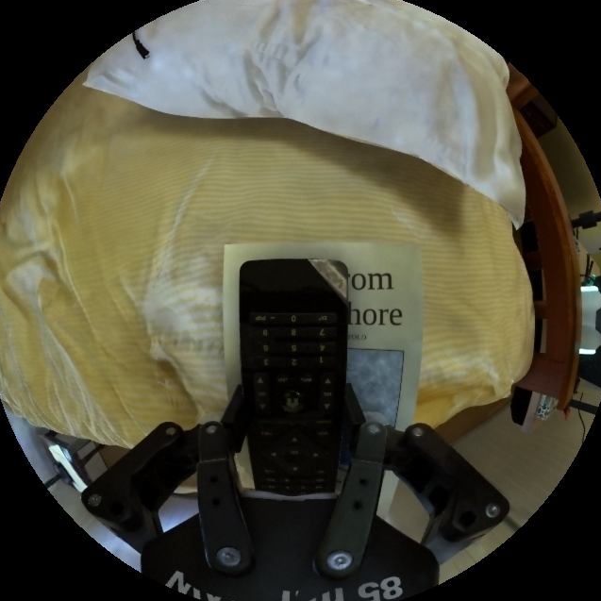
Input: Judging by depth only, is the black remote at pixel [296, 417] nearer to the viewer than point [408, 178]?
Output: Yes
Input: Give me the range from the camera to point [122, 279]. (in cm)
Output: 18.7 cm
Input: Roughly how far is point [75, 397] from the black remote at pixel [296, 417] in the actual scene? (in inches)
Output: 14.3 in
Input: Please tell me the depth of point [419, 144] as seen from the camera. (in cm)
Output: 15.3 cm
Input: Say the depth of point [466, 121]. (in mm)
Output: 112 mm
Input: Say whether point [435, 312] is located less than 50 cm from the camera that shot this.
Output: Yes
